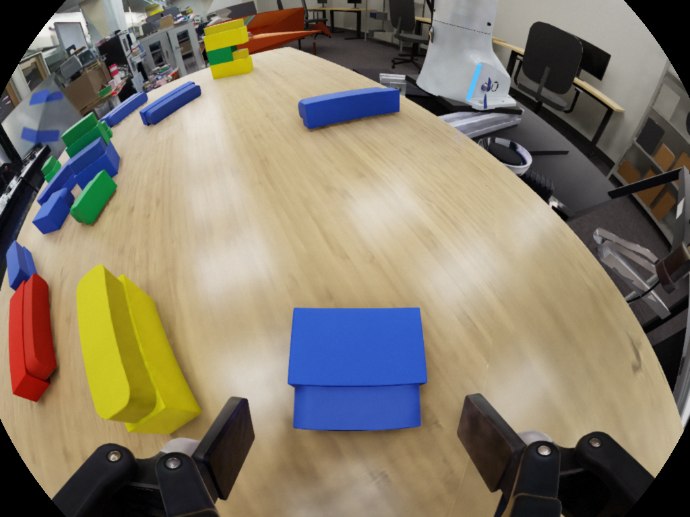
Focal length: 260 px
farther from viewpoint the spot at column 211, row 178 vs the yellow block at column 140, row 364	The spot at column 211, row 178.
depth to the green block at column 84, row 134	20.6 cm.
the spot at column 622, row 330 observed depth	13.6 cm.
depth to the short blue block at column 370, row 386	10.6 cm.
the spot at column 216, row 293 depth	16.5 cm.
